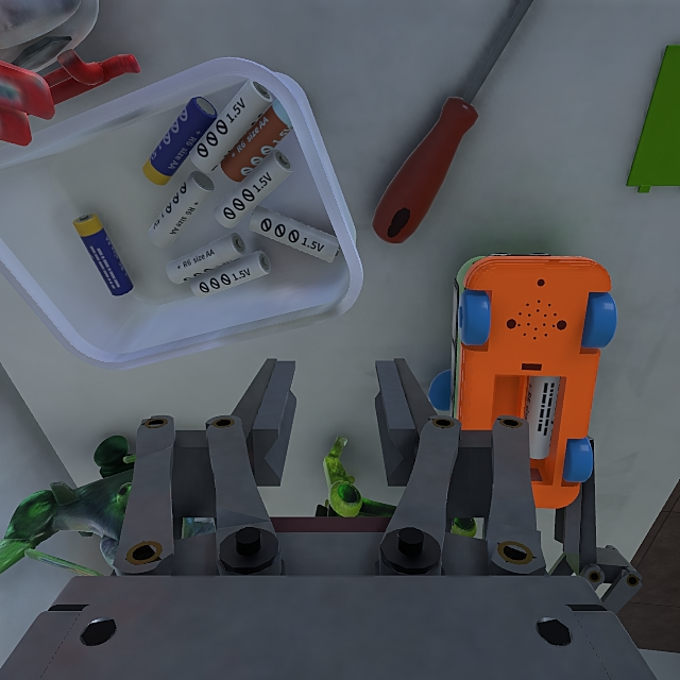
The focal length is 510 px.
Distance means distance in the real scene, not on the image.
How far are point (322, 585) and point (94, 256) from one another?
0.275m

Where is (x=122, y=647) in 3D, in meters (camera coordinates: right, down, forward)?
(-0.028, 0.040, 0.065)

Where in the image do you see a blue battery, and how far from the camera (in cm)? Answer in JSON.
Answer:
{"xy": [182, 142], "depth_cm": 24.7}

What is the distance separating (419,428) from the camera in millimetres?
146

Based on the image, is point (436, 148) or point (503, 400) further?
point (503, 400)

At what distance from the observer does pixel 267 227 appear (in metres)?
0.269

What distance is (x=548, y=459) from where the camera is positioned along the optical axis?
26.1cm

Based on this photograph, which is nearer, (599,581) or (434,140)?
(434,140)

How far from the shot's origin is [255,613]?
0.071 m

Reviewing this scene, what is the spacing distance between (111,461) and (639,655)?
0.411 metres

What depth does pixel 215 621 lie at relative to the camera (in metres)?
0.069

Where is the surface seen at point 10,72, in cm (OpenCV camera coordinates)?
(-10.0, -8.1, 15.4)

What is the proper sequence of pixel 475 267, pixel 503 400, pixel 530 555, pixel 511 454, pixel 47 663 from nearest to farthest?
pixel 47 663 → pixel 530 555 → pixel 511 454 → pixel 475 267 → pixel 503 400

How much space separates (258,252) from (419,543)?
226mm

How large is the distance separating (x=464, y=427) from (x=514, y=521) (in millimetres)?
156

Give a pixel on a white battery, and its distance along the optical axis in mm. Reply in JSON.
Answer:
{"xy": [251, 95], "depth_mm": 228}

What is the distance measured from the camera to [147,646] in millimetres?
66

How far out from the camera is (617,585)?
26.0 cm

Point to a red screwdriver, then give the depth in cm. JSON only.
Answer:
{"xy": [432, 152], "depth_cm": 23.2}

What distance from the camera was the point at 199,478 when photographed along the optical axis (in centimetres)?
13.7
